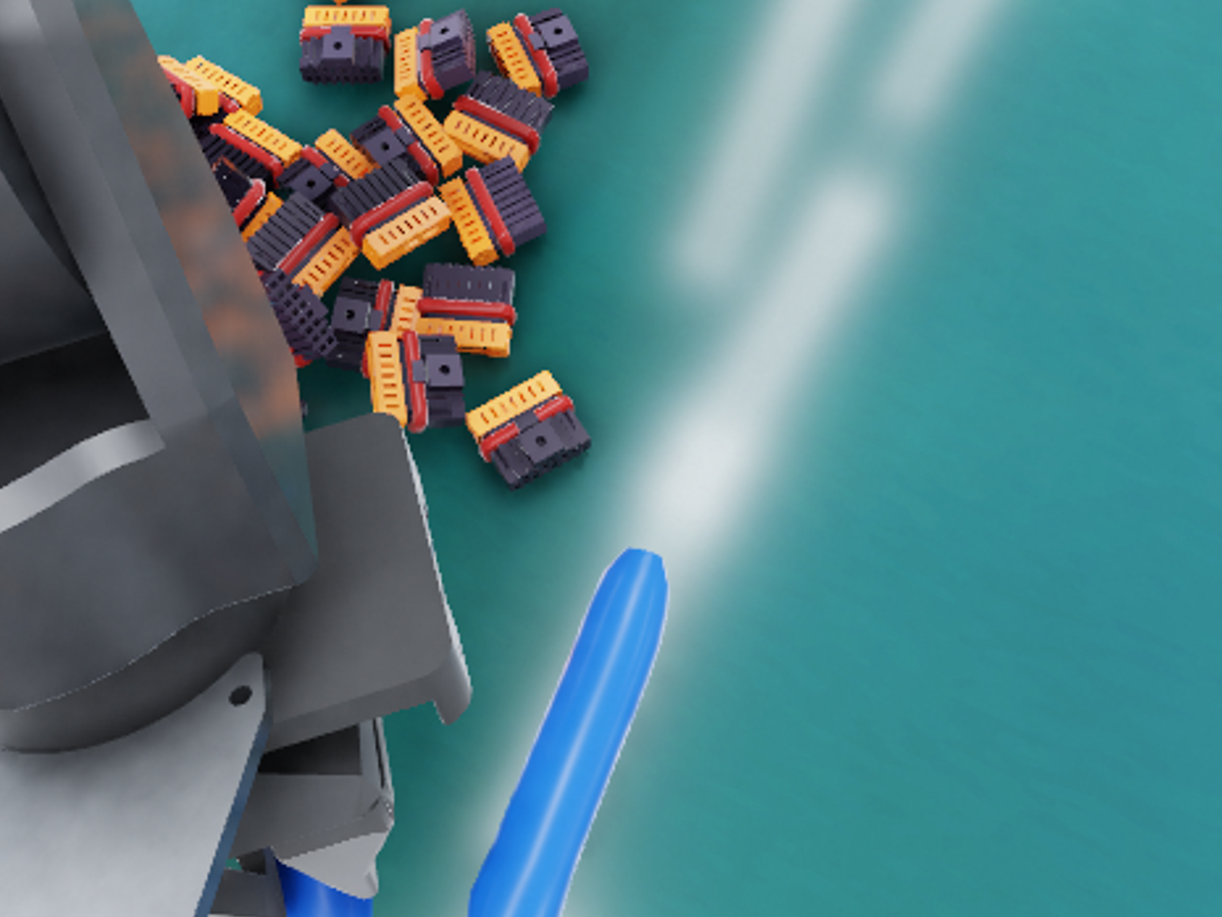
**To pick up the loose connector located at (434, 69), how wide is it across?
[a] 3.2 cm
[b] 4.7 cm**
[a] 3.2 cm

